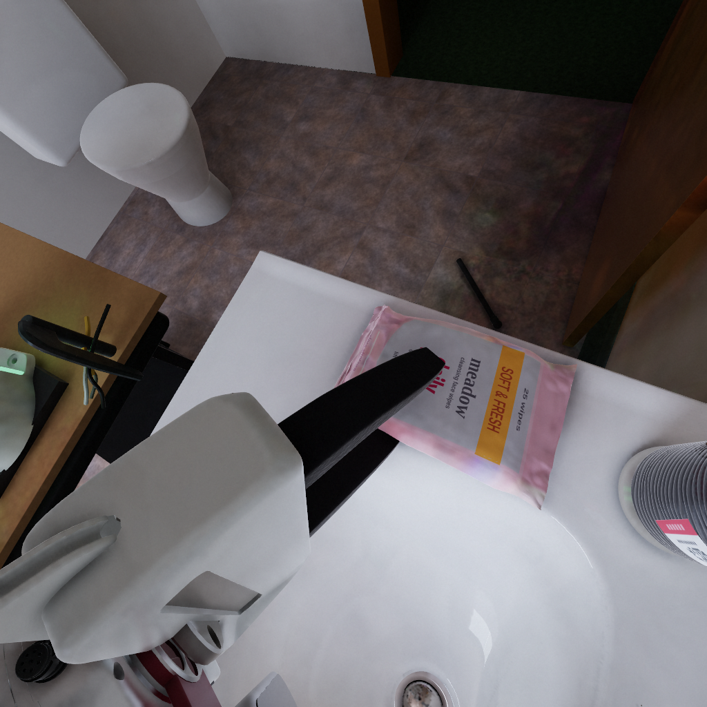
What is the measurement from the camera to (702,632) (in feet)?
0.654

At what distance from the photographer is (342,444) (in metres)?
0.140

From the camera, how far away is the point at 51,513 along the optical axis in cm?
9.5

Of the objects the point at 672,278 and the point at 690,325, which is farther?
the point at 672,278

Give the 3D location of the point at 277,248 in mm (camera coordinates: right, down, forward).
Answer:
(-301, -413, 1423)

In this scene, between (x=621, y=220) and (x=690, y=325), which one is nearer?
(x=690, y=325)

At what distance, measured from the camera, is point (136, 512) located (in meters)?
0.093

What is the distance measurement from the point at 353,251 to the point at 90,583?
1.318m

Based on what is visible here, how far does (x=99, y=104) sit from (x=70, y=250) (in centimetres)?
63.8

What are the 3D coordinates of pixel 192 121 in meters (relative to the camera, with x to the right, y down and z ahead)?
(-0.537, -0.773, 1.199)

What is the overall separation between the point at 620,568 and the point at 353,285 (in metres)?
0.269

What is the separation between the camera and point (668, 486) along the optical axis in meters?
0.175

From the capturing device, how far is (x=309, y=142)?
5.116ft

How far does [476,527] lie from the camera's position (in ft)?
0.986

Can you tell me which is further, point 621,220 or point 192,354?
point 192,354

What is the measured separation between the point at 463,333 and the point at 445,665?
12.14 inches

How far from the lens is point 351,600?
1.165 feet

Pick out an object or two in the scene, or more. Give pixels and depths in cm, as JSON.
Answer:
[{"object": "black rod", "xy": [496, 324], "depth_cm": 109.0}]
